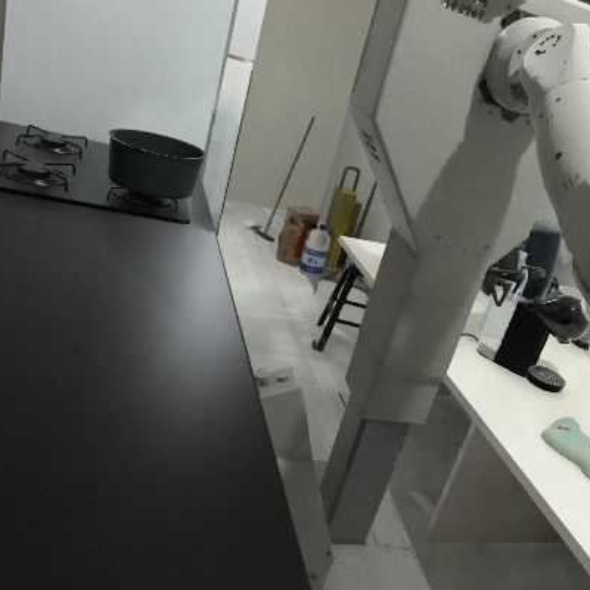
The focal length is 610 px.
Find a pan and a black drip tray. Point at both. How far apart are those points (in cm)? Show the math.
Pan: at (180, 164), depth ≈ 132.9 cm
Black drip tray: at (545, 382), depth ≈ 164.8 cm
Gap in the image plane ≈ 103.7 cm
Depth gap = 164.8 - 132.9 = 31.9 cm
Total distance = sqrt(gap in the image plane^2 + depth gap^2) = sqrt(103.7^2 + 31.9^2) = 108.5 cm
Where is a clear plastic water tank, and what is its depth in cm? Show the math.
Location: (491, 342)
Opposite edges: (482, 353), (512, 293)
Span in pixels = sqrt((512 - 482)^2 + (353 - 293)^2) = 67 px
Physical span ≈ 19.4 cm
Depth = focal length * physical span / span in pixels = 610 * 19.4 / 67 = 176.6 cm
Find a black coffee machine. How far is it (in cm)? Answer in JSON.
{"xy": [530, 335], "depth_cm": 166.2}
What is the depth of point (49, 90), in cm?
179.0
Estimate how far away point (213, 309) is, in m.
1.027
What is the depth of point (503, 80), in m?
1.022
